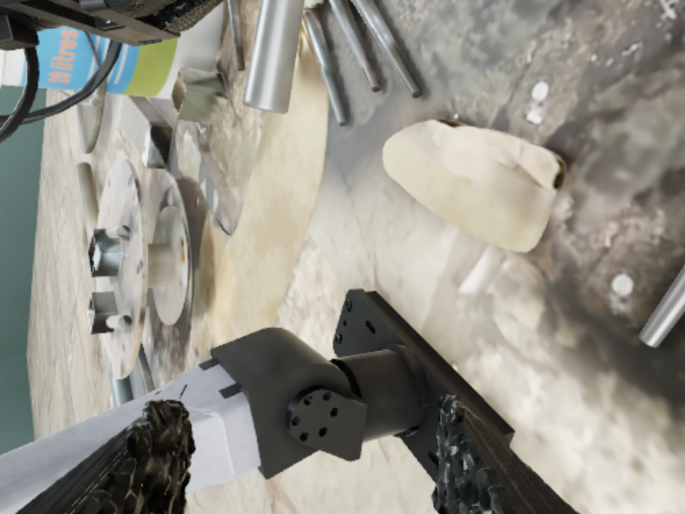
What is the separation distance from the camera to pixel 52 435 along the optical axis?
1.045ft

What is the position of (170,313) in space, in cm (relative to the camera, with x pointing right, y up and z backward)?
(-30.7, -9.8, -101.2)

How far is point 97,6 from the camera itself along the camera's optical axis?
0.184 metres

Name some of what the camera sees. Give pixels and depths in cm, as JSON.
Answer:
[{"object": "round metal plate", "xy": [109, 305], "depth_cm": 96.6}, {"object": "metal pin", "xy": [405, 75], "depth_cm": 44.1}, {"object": "square tube offcut", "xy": [200, 87], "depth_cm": 78.0}, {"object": "beige slab", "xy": [445, 155], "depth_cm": 39.0}]

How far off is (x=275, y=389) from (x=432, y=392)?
5.21 inches

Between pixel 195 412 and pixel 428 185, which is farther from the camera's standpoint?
pixel 428 185

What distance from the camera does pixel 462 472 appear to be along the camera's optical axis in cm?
8.1

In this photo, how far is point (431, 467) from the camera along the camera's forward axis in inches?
16.08

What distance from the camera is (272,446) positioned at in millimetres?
339

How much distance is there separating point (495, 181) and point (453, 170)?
41 millimetres

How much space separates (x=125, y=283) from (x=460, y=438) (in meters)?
0.909

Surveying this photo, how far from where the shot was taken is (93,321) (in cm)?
95.6

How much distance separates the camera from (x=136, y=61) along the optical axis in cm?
79.7

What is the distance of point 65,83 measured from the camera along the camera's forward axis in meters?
0.808

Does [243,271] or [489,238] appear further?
[243,271]

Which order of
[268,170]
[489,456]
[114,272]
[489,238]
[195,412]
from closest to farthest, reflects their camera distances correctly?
[489,456], [195,412], [489,238], [268,170], [114,272]

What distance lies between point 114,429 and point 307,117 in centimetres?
38.7

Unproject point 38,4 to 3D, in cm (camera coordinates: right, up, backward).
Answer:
(-10.0, 8.4, -17.9)
